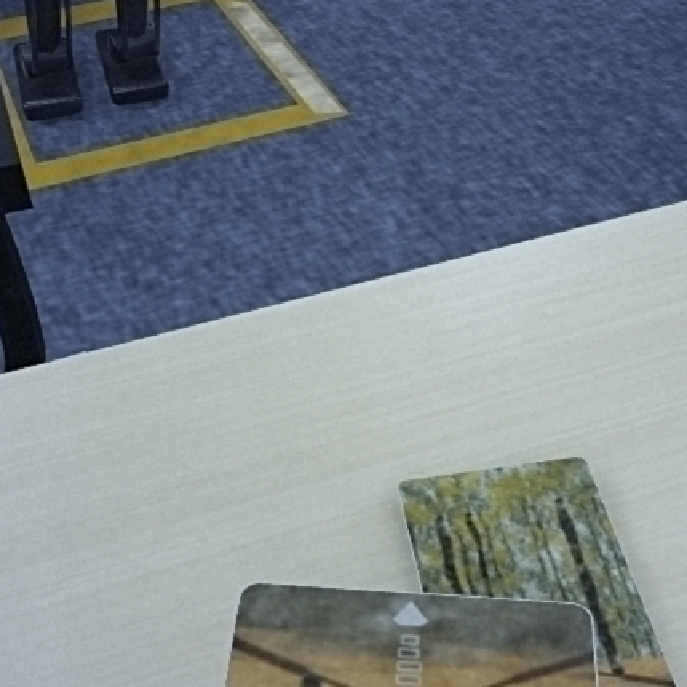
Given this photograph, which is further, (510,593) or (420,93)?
(420,93)

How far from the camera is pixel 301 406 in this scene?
1.156 feet

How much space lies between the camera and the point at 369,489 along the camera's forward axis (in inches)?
12.80

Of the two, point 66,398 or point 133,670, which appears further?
point 66,398

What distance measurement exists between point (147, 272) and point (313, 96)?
0.53 metres

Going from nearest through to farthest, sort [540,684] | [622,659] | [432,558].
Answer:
[540,684], [622,659], [432,558]

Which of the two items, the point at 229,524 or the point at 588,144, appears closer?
the point at 229,524

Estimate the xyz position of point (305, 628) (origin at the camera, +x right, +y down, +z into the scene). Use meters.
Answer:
(-0.006, 0.042, 0.174)

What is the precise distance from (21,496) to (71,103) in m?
1.74

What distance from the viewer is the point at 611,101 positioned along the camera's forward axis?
6.462 ft

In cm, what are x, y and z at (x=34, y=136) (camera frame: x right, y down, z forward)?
(-50.4, -33.7, 195.9)

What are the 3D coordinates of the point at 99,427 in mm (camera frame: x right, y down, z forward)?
(-72, 25, 350)

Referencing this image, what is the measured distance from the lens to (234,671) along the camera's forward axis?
0.552ft

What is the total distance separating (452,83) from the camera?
2.04m

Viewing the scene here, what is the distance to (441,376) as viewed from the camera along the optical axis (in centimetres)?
36.0

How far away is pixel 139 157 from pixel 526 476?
5.415 feet

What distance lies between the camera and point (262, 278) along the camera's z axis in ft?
5.37

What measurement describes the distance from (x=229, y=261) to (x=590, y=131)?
2.121 feet

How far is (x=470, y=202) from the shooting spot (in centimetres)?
175.8

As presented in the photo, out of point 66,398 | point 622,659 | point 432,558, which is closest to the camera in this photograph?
point 622,659

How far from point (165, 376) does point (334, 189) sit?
4.776 ft

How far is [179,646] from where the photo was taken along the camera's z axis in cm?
28.9

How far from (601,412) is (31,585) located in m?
0.17
